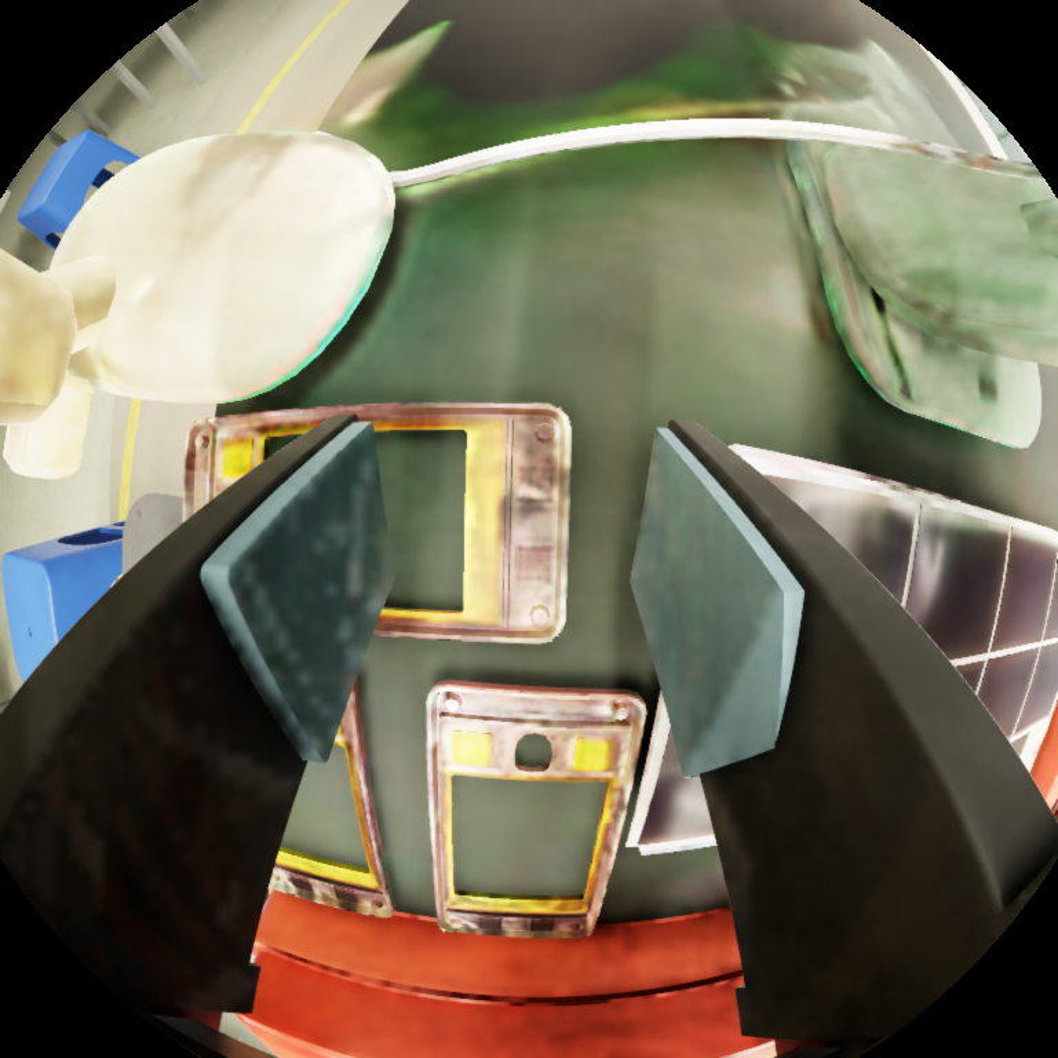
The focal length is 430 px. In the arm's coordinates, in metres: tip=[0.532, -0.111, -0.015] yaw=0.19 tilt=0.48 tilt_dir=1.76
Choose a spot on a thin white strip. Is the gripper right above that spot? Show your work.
Thin white strip: pixel (798, 132)
Going straight down, the gripper lands at: (513, 506)
Gap right in the picture ≈ 0.055 m
Gap up in the picture ≈ 0.080 m
Picture right, in the arm's axes = (cos(yaw), sin(yaw)) = (cos(0.19), sin(0.19)) = (0.982, 0.189)
Picture up, in the arm's axes = (-sin(yaw), cos(yaw)) = (-0.189, 0.982)
Move = gap right × picture right + gap up × picture up = 0.055 × (0.982, 0.189) + 0.080 × (-0.189, 0.982) = (0.039, 0.089) m
New position = tip + move = (0.532, -0.111) + (0.039, 0.089) = (0.571, -0.022) m
Distance to move = √(0.039² + 0.089²) = 0.097 m
Lined up (within 0.02 m)? 0.097 ≥ 0.02, so no
